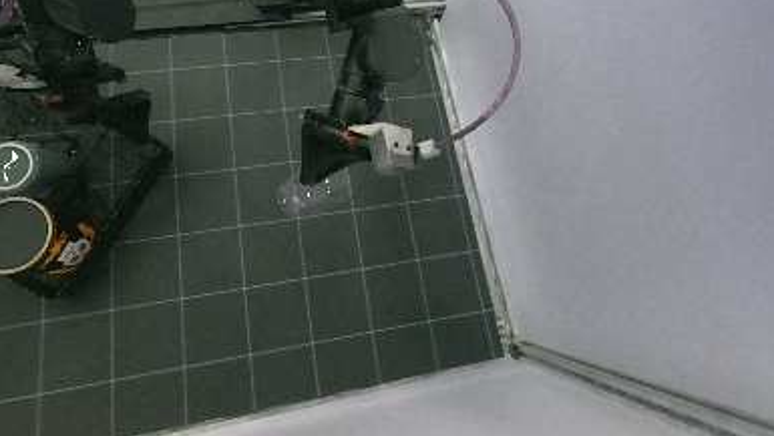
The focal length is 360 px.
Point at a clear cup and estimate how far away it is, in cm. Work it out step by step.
Position in the image: (296, 201)
Edge pixels: (277, 203), (347, 172)
Apparent span = √((347 − 277)² + (203 − 172)²) = 77 px
Real span ≈ 11.5 cm
Depth = focal length × real span ÷ apparent span = 360 × 11.5 ÷ 77 = 53.8 cm
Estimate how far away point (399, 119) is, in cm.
73.1
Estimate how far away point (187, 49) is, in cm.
72.2
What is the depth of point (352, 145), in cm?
40.1
